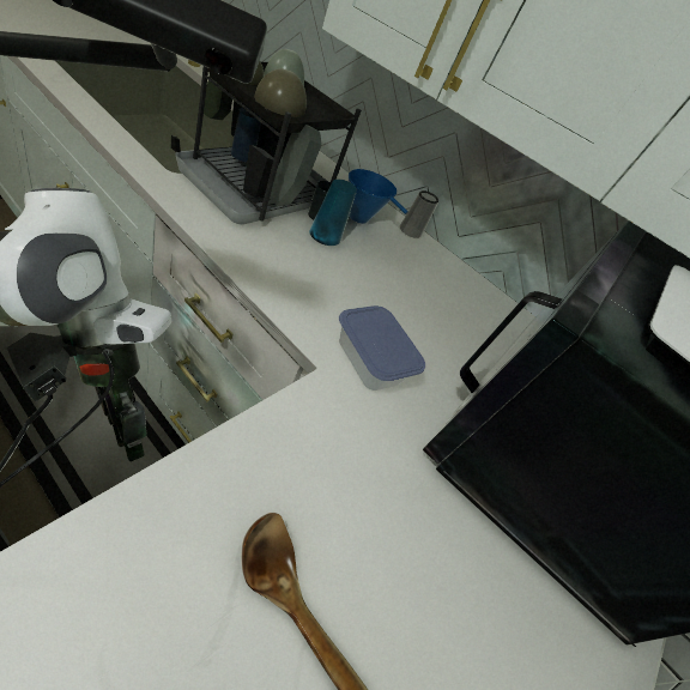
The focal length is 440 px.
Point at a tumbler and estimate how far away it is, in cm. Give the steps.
Position in the image: (430, 201)
Opposite edges: (408, 235), (429, 192)
Apparent size = √((429 - 408)² + (235 - 192)²) = 48 px
True size ≈ 12.3 cm
Distance from the camera = focal length · true size / apparent size = 440 · 12.3 / 48 = 112.8 cm
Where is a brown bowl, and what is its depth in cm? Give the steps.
Position in the image: (285, 95)
Opposite edges: (258, 83), (306, 99)
Apparent size = √((306 - 258)² + (99 - 83)²) = 51 px
True size ≈ 10.1 cm
Distance from the camera = focal length · true size / apparent size = 440 · 10.1 / 51 = 87.1 cm
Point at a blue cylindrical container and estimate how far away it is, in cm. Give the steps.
Position in the image: (331, 217)
Opposite edges: (321, 244), (346, 181)
Apparent size = √((346 - 321)² + (244 - 181)²) = 68 px
True size ≈ 15.2 cm
Distance from the camera = focal length · true size / apparent size = 440 · 15.2 / 68 = 98.4 cm
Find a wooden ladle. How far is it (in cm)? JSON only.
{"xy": [261, 562], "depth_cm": 53.5}
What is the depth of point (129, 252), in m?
1.216
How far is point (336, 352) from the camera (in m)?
0.821
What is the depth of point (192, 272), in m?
1.010
